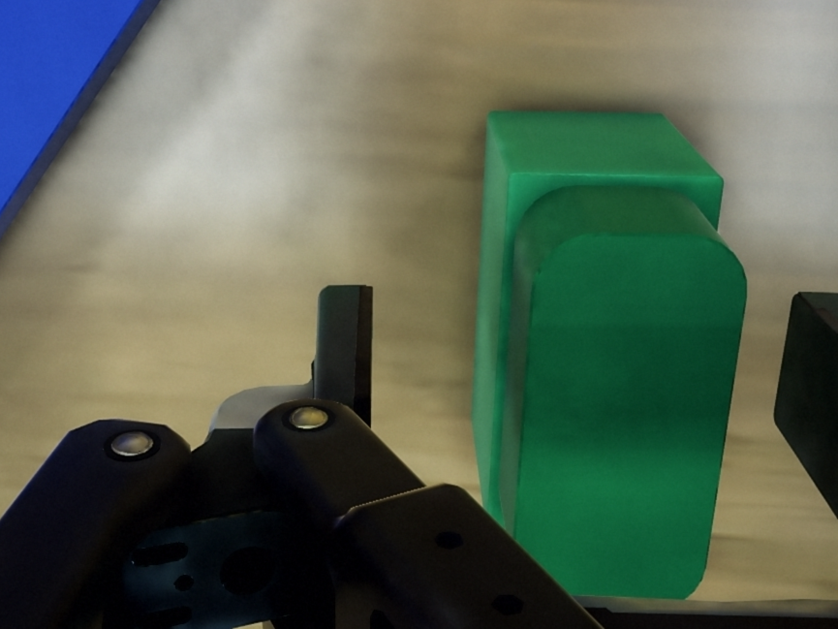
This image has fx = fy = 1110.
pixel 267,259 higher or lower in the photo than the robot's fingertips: higher
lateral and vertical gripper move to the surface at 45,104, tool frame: 8.1 cm to the left / 3.3 cm up
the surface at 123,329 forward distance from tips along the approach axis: 4.1 cm
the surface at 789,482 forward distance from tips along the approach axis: 3.9 cm
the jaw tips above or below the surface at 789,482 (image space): above
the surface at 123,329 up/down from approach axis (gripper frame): 1.9 cm down
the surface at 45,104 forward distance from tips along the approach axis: 1.1 cm
